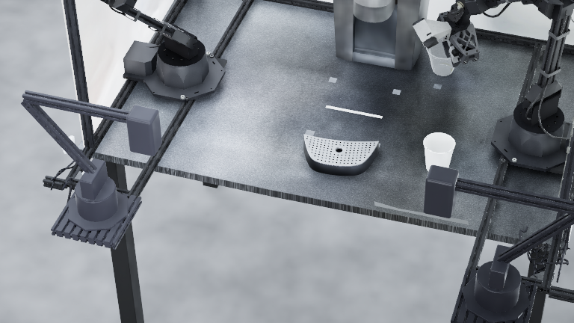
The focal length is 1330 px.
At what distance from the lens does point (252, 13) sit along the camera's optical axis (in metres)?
3.719

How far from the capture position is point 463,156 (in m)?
3.269

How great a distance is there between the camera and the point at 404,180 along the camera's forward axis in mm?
3208

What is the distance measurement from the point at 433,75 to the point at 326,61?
28.5 cm

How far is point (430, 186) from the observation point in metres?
2.708

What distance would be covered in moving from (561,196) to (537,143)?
0.956 ft

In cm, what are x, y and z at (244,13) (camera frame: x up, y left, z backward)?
(41.0, 11.9, -369.6)

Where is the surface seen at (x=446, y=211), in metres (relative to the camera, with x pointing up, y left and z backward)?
(-0.104, -0.328, -2.740)

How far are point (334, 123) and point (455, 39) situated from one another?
370 mm

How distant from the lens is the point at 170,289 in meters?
3.951

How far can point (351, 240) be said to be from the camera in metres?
4.094

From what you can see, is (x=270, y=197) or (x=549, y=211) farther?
(x=270, y=197)

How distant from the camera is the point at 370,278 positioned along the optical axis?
3.976m

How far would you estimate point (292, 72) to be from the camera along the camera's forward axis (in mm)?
3523

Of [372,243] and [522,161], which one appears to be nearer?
[522,161]

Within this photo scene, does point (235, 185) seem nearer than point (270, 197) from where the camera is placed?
Yes

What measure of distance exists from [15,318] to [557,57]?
1763 millimetres
